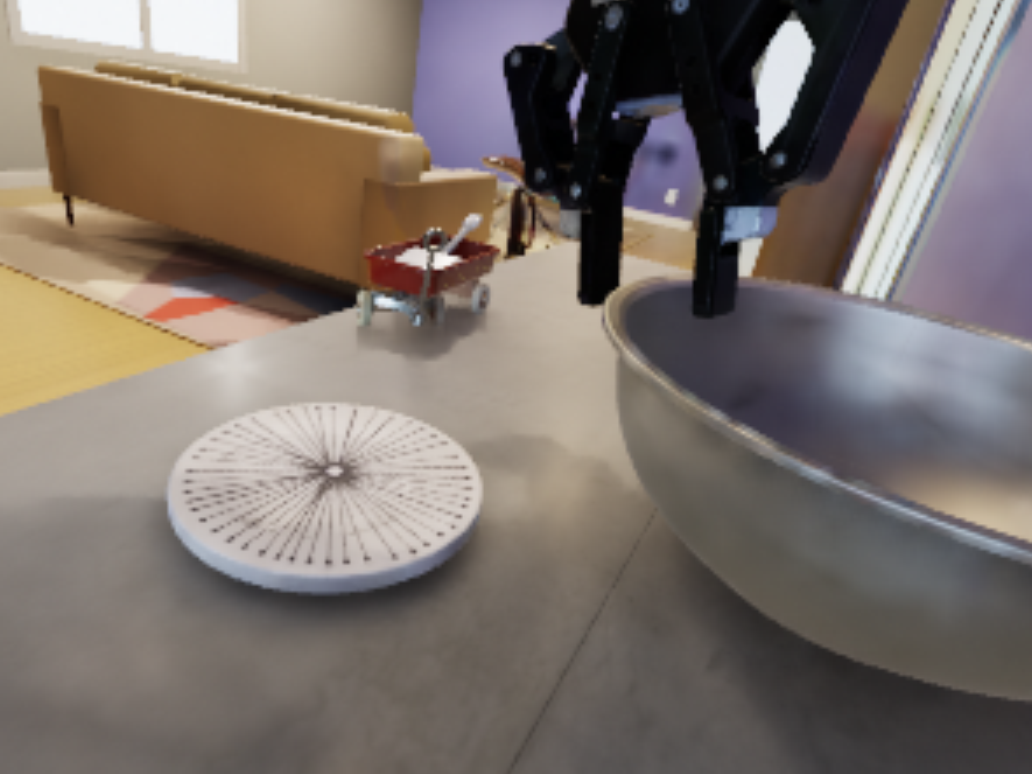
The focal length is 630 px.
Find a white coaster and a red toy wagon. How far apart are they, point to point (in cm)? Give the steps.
White coaster: pixel (292, 488), depth: about 20.6 cm
Red toy wagon: pixel (407, 288), depth: about 34.8 cm
Difference in the image plane: about 9.2 cm
Depth difference = 34.8 - 20.6 = 14.2 cm
Total distance = sqrt(difference in the image plane^2 + depth difference^2) = sqrt(9.2^2 + 14.2^2) = 16.9 cm
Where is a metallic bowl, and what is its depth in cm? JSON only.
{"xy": [774, 411], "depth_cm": 27.8}
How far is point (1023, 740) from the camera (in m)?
0.167
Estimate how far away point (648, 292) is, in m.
0.237
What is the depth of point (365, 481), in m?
0.215
